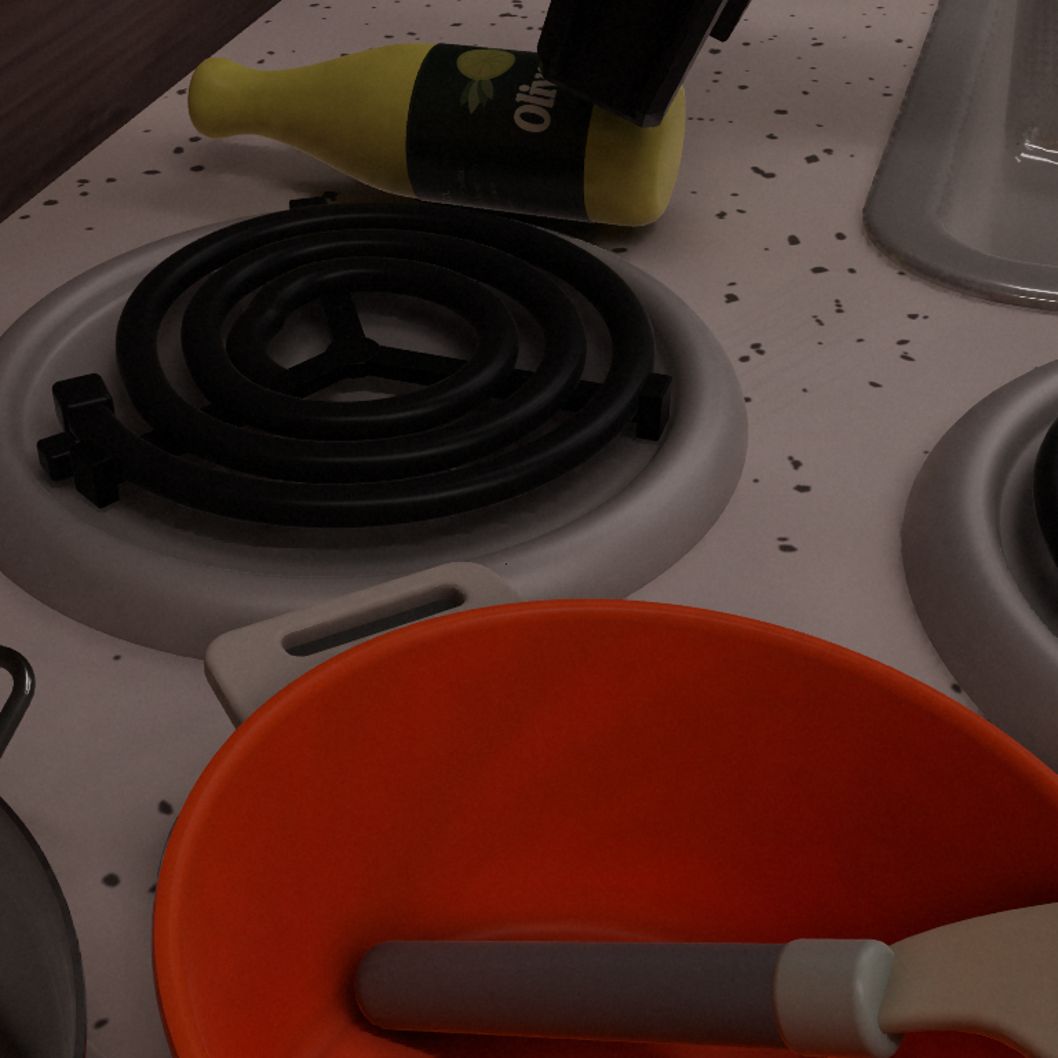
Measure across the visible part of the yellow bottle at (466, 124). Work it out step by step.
Real size: about 10.8 cm
Edges: (189, 88), (681, 153)
Size in pixels = sqrt((681 - 189)^2 + (153 - 88)^2) = 496 px
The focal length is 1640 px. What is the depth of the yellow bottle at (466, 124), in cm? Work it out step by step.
Distance from the camera = focal length * real size / size in pixels = 1640 * 10.8 / 496 = 35.7 cm
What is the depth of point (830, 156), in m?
0.37
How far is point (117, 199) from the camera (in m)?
0.37
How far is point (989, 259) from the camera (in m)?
0.32
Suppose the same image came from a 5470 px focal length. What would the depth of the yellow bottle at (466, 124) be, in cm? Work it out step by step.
Distance from the camera = focal length * real size / size in pixels = 5470 * 10.8 / 496 = 119.1 cm
